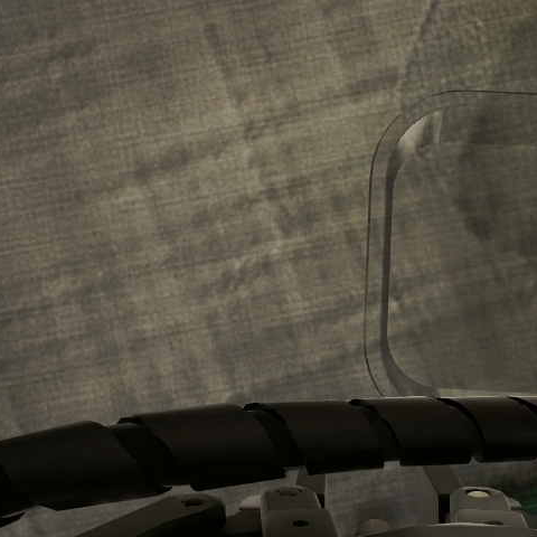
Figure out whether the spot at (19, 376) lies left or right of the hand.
left
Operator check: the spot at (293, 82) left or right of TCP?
left
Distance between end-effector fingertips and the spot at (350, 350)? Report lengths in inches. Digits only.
1.6
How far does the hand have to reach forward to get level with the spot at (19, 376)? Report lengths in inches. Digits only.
0.5
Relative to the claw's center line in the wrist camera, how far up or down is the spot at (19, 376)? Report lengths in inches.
up 1.2
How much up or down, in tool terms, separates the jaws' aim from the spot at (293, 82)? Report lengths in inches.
up 4.7
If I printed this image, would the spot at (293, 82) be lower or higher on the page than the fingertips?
higher
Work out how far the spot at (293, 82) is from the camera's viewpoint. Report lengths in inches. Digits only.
7.9
